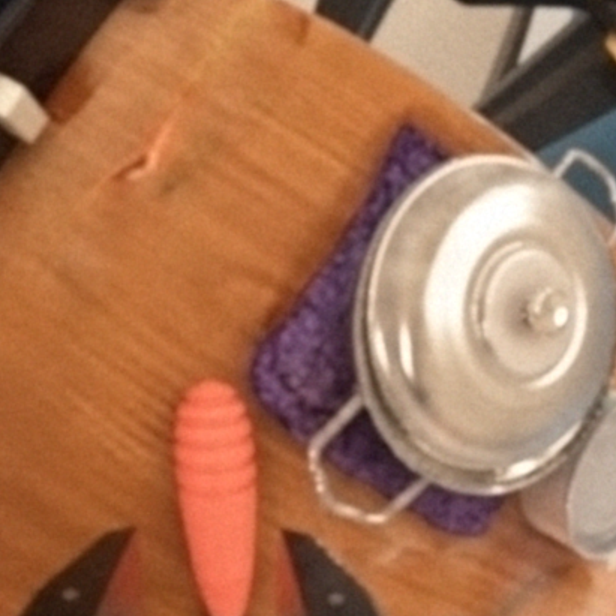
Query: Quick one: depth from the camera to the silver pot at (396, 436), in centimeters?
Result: 13.4 centimeters
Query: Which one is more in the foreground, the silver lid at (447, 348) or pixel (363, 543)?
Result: the silver lid at (447, 348)
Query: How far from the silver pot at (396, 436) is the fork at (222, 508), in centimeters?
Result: 5.5 centimeters
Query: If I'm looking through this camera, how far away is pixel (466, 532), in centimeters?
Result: 16.6 centimeters
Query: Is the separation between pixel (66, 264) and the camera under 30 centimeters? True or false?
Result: true
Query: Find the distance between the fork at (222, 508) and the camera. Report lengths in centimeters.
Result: 13.6 centimeters
